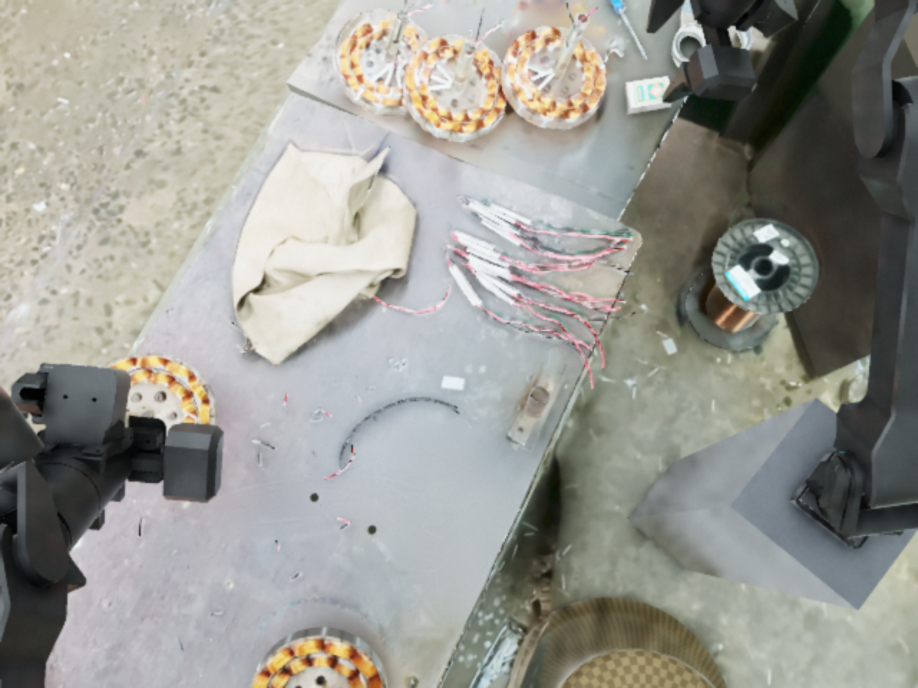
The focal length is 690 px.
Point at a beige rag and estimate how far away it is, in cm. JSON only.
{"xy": [304, 237], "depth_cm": 73.8}
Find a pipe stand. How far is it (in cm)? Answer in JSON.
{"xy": [540, 404], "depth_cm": 63.9}
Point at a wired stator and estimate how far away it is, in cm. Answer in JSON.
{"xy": [466, 66], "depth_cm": 74.2}
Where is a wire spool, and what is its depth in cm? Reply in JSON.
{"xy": [755, 274], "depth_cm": 119.4}
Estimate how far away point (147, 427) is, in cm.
56.5
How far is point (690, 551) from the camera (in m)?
1.06
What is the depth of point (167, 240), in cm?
183.3
